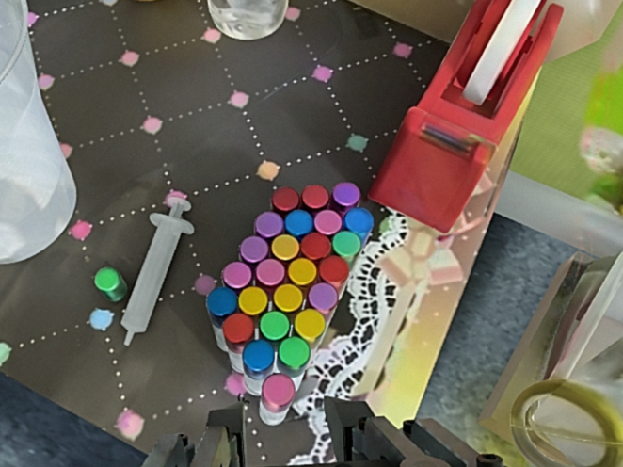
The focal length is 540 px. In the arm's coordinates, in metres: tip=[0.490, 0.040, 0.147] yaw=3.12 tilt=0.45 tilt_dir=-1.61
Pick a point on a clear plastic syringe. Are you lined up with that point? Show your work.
Clear plastic syringe: at (149, 296)
Going straight down, the gripper lands at: (275, 432)
Gap right in the image ~ -0.076 m
Gap up in the image ~ 0.088 m
Image right, in the arm's axes = (cos(yaw), sin(yaw)) = (cos(3.12), sin(3.12)) = (-1.000, 0.022)
Image up, in the arm's axes = (-sin(yaw), cos(yaw)) = (-0.022, -1.000)
Move = gap right * image right + gap up * image up = -0.076 * (-1.000, 0.022) + 0.088 * (-0.022, -1.000) = (0.074, -0.090) m
Goal = tip + move = (0.490, 0.040) + (0.074, -0.090) = (0.564, -0.050) m
Length of the move = sqrt(0.074**2 + (-0.090)**2) = 0.117 m
Lined up (within 0.02 m)? 0.117 >= 0.02, so no
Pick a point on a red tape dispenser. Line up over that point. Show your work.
Red tape dispenser: at (424, 169)
Going straight down, the gripper lands at: (275, 432)
Gap right in the image ~ 0.104 m
Gap up in the image ~ 0.147 m
Image right, in the arm's axes = (cos(yaw), sin(yaw)) = (cos(3.12), sin(3.12)) = (-1.000, 0.022)
Image up, in the arm's axes = (-sin(yaw), cos(yaw)) = (-0.022, -1.000)
Move = gap right * image right + gap up * image up = 0.104 * (-1.000, 0.022) + 0.147 * (-0.022, -1.000) = (-0.107, -0.145) m
Goal = tip + move = (0.490, 0.040) + (-0.107, -0.145) = (0.383, -0.105) m
Length of the move = sqrt((-0.107)**2 + (-0.145)**2) = 0.180 m
Lined up to begin with (within 0.02 m)? 0.180 >= 0.02, so no
